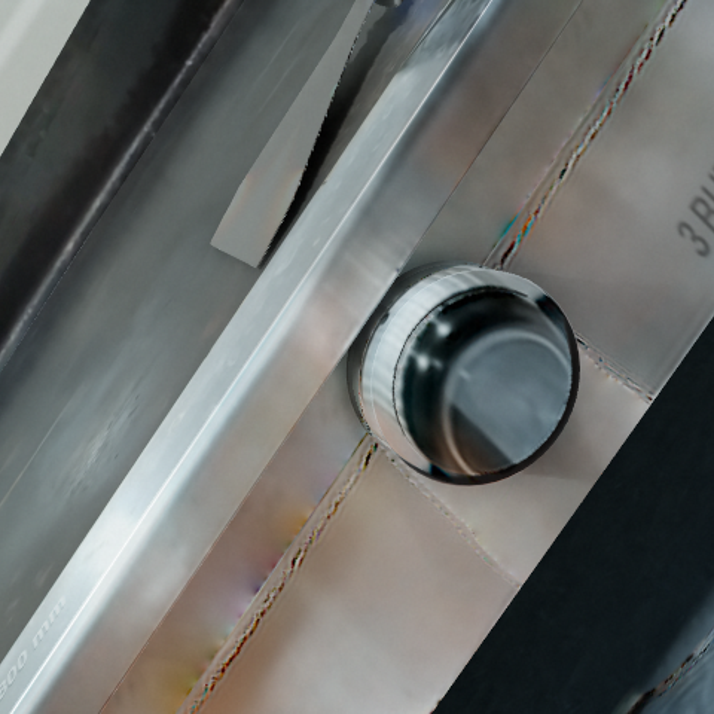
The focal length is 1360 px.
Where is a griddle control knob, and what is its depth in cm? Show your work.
Position in the image: (454, 327)
Opposite edges: (405, 463), (529, 280)
Span in the image = sqrt((529 - 405)^2 + (463 - 280)^2) = 221 px
True span: about 7.3 cm
Distance from the camera = focal length * true span / span in the image = 1360 * 7.3 / 221 = 44.9 cm
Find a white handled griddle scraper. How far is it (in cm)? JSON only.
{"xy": [250, 222], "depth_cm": 57.4}
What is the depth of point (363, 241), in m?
0.45
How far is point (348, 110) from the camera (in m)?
0.56
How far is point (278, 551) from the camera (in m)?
0.48
